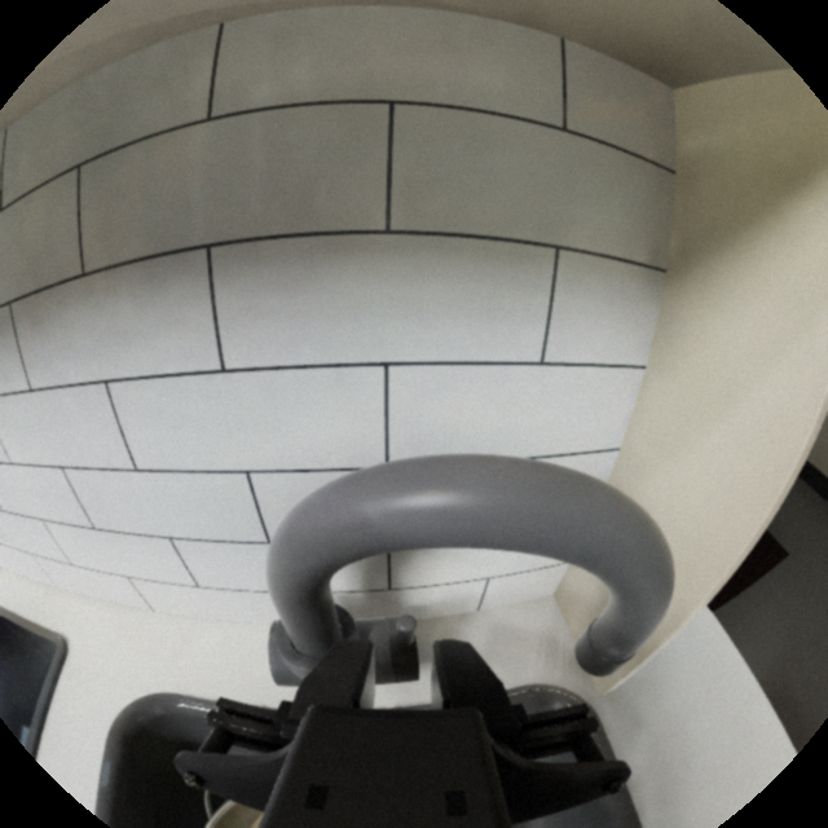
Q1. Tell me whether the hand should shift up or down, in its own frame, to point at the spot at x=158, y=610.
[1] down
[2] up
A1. [1]

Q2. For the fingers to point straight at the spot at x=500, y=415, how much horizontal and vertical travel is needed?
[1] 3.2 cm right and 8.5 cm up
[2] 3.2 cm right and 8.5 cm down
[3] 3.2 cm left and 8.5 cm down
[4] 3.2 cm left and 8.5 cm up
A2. [1]

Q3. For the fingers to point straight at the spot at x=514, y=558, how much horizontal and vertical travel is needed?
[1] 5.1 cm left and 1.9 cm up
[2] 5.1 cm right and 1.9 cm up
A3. [2]

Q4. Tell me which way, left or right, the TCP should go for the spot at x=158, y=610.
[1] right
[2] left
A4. [2]

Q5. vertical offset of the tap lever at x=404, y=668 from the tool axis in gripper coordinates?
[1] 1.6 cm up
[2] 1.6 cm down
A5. [2]

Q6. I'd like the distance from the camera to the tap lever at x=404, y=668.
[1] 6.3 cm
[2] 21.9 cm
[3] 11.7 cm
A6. [3]

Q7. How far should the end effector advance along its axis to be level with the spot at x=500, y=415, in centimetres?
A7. 0.8 cm

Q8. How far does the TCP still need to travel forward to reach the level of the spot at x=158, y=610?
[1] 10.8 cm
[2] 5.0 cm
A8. [2]

